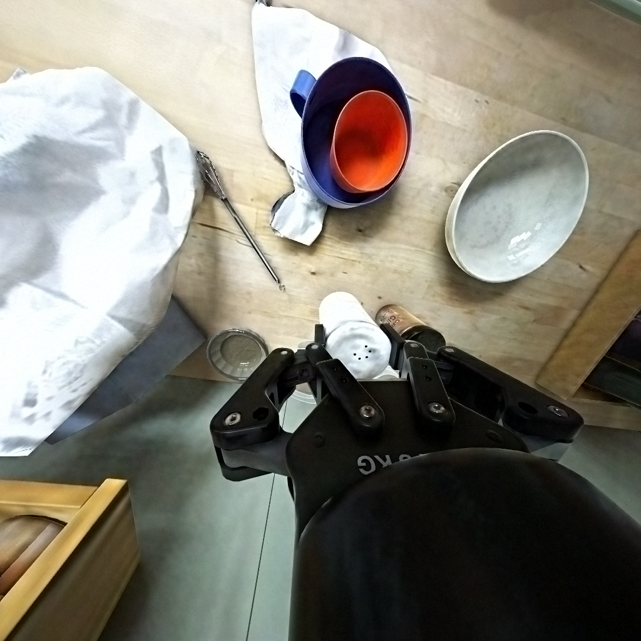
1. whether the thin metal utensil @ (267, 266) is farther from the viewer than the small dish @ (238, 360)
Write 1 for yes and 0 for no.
0
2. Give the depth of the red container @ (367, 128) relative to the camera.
8.0 in
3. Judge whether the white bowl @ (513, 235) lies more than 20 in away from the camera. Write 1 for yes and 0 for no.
0
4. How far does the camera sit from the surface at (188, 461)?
8.6 in
